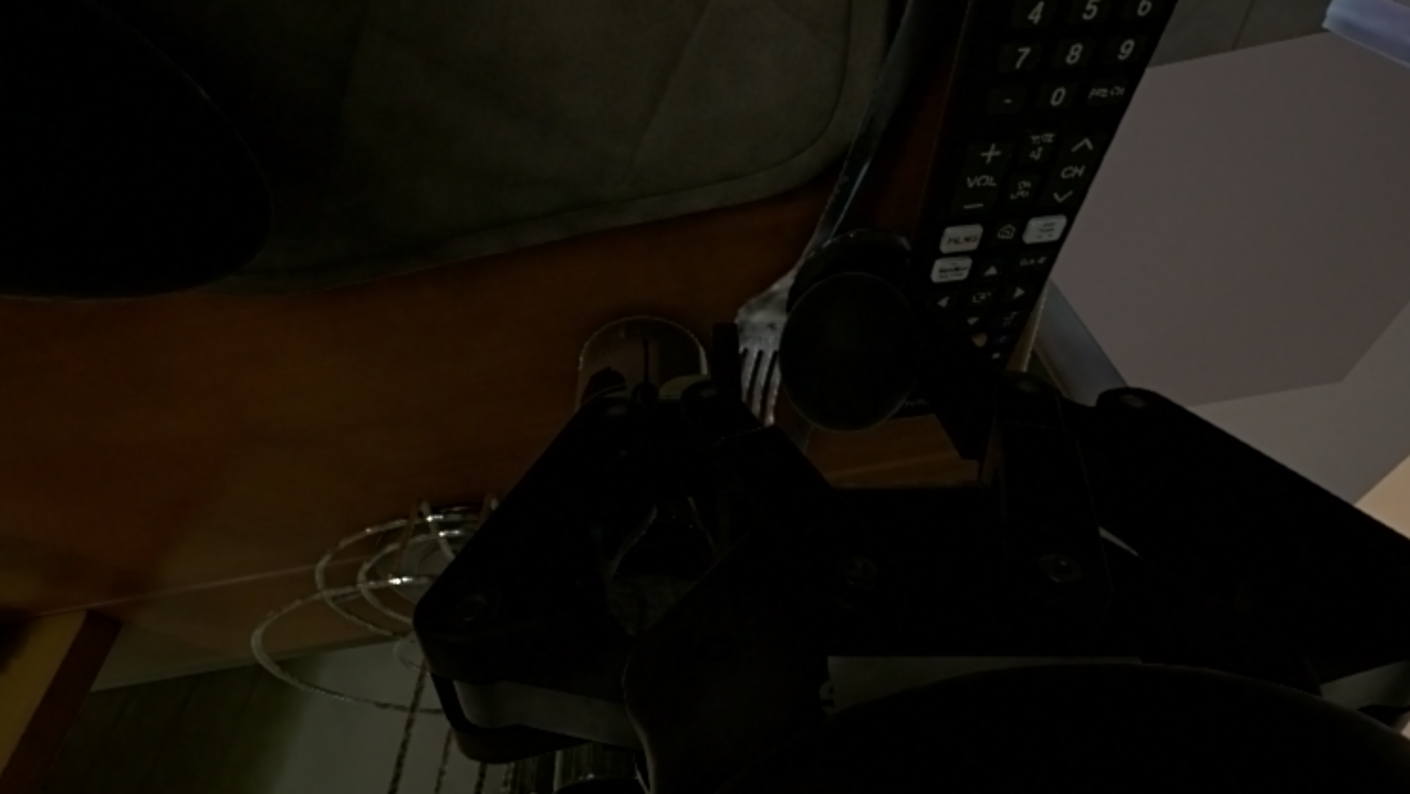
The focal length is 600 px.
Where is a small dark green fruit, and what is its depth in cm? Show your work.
Position in the image: (843, 362)
Edge pixels: (850, 272), (850, 432)
Apparent size = 432 - 272 = 160 px
Physical size ~ 4.5 cm
Distance = focal length * physical size / apparent size = 600 * 4.5 / 160 = 16.9 cm
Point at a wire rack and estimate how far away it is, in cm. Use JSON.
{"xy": [397, 556], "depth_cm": 21.6}
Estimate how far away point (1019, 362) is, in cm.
23.7
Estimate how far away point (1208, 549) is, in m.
0.11
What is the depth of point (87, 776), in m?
0.37
